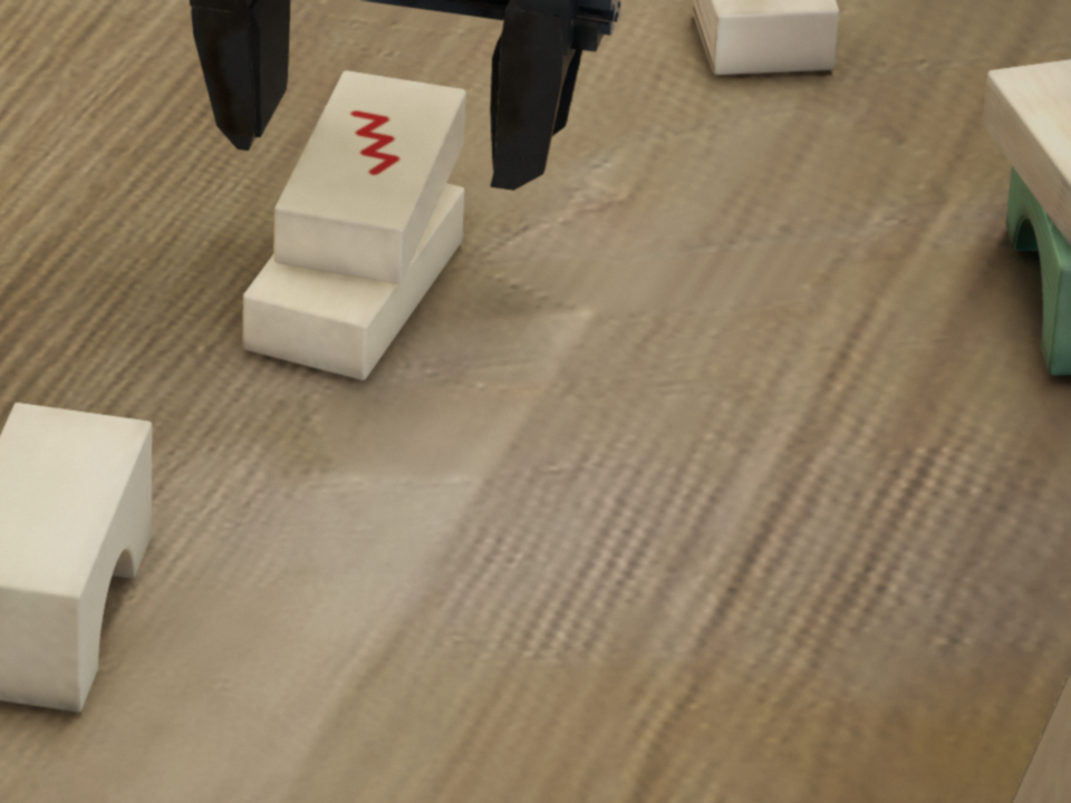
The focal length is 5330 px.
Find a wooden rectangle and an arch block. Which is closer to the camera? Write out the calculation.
Wooden rectangle: at (392, 128), depth ≈ 119.6 cm
Arch block: at (73, 475), depth ≈ 108.7 cm
Comparison: 108.7 < 119.6
Answer: arch block
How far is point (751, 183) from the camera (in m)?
1.237
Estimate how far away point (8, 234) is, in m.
1.212
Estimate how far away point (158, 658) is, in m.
1.088
